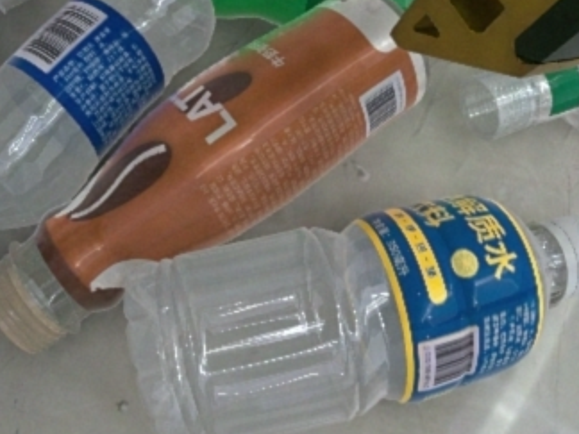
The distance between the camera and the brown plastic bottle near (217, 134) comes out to 16.4cm.
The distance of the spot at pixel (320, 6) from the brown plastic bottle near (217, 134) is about 6.9cm.
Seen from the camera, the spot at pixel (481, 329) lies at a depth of 14.0cm.
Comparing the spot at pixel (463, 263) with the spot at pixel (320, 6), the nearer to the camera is the spot at pixel (463, 263).
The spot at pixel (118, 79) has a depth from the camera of 18.4cm.
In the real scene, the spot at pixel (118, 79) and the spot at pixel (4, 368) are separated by 12.0cm, point to point.
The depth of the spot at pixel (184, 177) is 16.3cm.
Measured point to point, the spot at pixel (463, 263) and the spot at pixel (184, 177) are 8.8cm apart.
